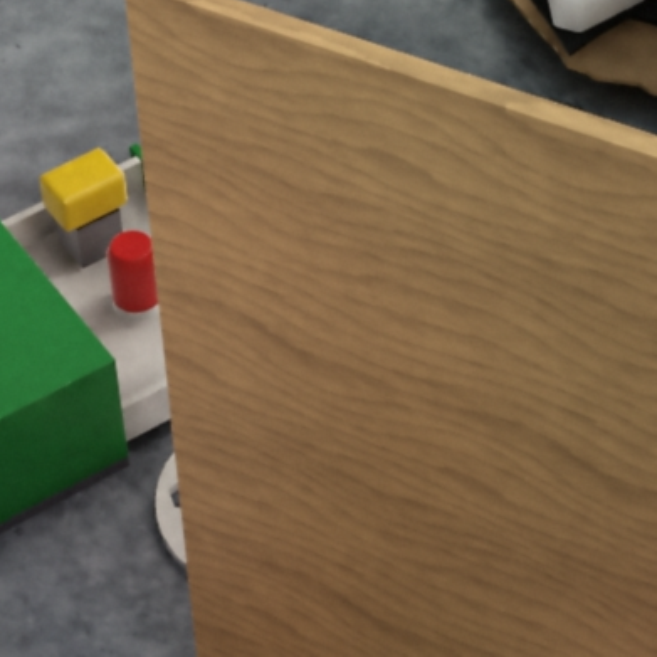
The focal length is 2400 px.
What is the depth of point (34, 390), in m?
0.641
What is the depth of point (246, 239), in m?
0.456
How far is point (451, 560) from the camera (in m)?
0.492
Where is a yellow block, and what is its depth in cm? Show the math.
Position in the image: (99, 190)
Edges: (45, 208), (120, 170)
Size in the image = sqrt((120 - 45)^2 + (208 - 170)^2) = 84 px
Physical size: about 2.6 cm
Depth = focal length * physical size / size in the image = 2400 * 2.6 / 84 = 74.3 cm
